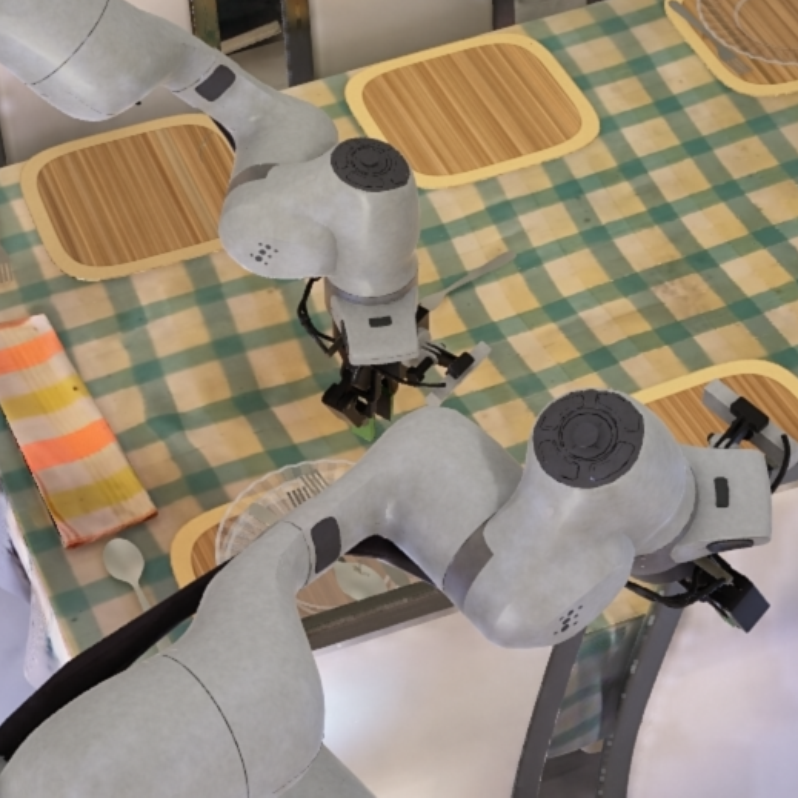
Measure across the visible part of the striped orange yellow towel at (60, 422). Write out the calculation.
Physical span ≈ 9.9 cm
Edge pixels: (16, 444), (96, 406)
Span in the image = √((96 − 16)² + (444 − 406)²) = 89 px
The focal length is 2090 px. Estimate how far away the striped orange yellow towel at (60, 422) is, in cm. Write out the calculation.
Distance = focal length × physical span ÷ span in the image = 2090 × 9.9 ÷ 89 = 232.5 cm
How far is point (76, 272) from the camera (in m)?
2.430
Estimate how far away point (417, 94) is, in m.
2.627
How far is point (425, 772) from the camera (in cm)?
203.6
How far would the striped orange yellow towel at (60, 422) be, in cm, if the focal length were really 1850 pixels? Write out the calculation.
Distance = focal length × physical span ÷ span in the image = 1850 × 9.9 ÷ 89 = 205.8 cm
